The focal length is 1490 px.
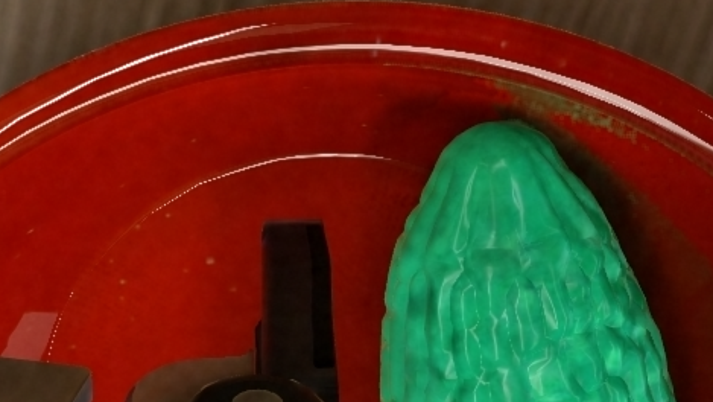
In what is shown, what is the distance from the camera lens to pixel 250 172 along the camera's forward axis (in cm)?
22.8

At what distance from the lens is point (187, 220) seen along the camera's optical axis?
0.756 ft

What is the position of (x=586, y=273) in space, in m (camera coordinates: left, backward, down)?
(-0.030, -0.203, 0.010)

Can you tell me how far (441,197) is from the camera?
0.20m

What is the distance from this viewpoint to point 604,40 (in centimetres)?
22.9

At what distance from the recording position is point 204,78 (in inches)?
6.74

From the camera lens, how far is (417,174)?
0.756 ft

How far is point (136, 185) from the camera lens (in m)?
0.22

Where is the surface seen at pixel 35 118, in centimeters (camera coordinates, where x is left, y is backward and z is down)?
(3.7, -17.0, -1.0)

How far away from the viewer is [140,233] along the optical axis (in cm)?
23.1

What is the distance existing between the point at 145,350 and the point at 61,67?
79mm

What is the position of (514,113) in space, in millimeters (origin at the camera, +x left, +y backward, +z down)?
(-21, -206, -12)

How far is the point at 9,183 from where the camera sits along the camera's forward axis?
18.8 centimetres
